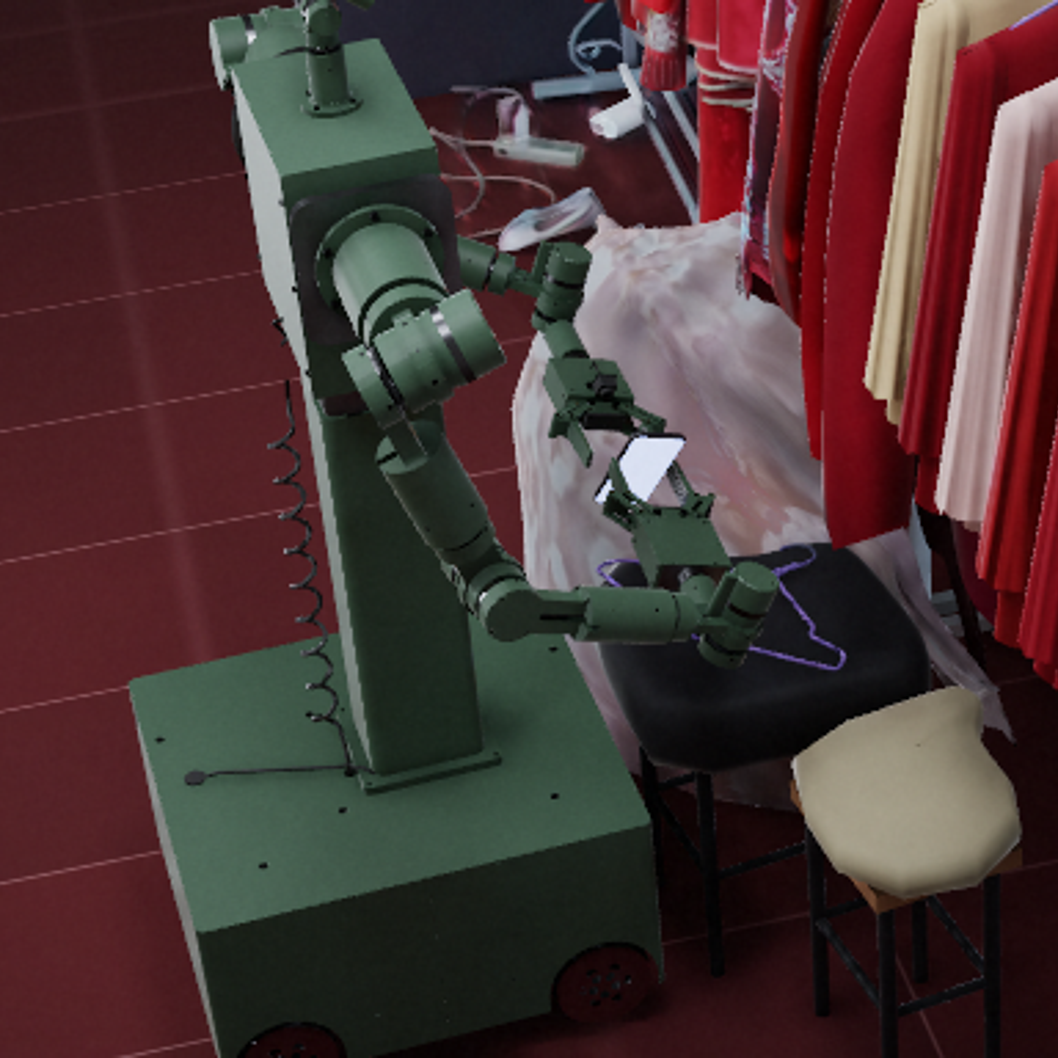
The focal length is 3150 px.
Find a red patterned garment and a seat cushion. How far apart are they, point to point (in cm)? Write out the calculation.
Red patterned garment: at (770, 114), depth ~ 374.4 cm
Seat cushion: at (913, 770), depth ~ 371.3 cm
Difference in the image plane ~ 79.4 cm
Depth difference = 374.4 - 371.3 = 3.1 cm
Total distance = sqrt(difference in the image plane**2 + depth difference**2) = sqrt(79.4**2 + 3.1**2) = 79.5 cm
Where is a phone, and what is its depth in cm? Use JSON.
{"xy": [654, 453], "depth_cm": 385.1}
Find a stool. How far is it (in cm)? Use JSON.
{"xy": [987, 965], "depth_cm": 380.9}
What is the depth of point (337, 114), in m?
3.506
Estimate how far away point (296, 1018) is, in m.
3.873
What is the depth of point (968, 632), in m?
4.328
